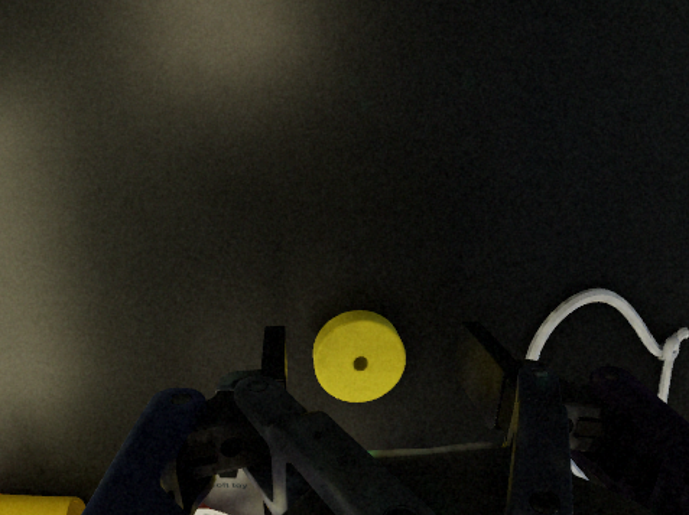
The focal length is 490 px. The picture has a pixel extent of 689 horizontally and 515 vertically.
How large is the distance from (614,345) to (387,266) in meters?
0.117

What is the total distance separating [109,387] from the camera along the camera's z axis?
180mm

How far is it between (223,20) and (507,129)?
107 mm

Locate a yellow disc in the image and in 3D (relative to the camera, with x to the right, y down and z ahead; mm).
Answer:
(357, 368), at (5, 41, 177)

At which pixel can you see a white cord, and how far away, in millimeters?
[601,295], 187 millimeters

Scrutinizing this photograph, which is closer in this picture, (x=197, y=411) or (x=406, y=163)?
(x=197, y=411)

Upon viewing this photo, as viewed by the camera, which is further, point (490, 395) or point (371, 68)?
point (371, 68)

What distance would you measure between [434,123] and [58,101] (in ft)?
0.440

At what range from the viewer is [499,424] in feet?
0.444

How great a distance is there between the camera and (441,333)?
19.0cm

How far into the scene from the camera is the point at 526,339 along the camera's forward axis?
7.68 inches

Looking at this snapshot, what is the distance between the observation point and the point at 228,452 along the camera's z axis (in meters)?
0.114

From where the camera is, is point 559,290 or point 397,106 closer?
point 397,106

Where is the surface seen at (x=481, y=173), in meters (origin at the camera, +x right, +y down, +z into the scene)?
(0.050, -0.031, 0.175)

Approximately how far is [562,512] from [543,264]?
13.1 cm

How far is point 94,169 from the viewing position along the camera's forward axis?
15.8 cm

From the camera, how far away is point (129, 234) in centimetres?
16.6

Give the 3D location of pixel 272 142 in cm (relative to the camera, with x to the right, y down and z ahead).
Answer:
(-2.4, -4.0, 16.4)

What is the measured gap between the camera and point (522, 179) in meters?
0.177
